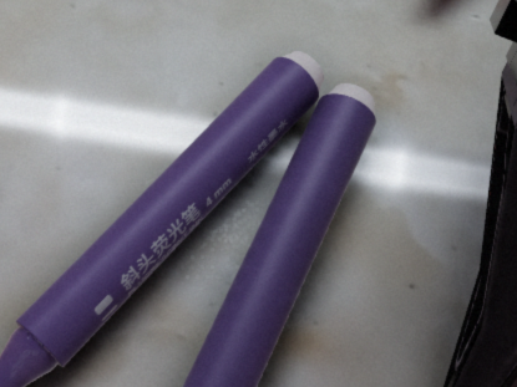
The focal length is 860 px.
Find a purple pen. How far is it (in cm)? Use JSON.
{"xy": [233, 359], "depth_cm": 18.4}
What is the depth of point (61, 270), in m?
0.209
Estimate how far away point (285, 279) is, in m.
0.193
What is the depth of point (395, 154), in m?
0.224
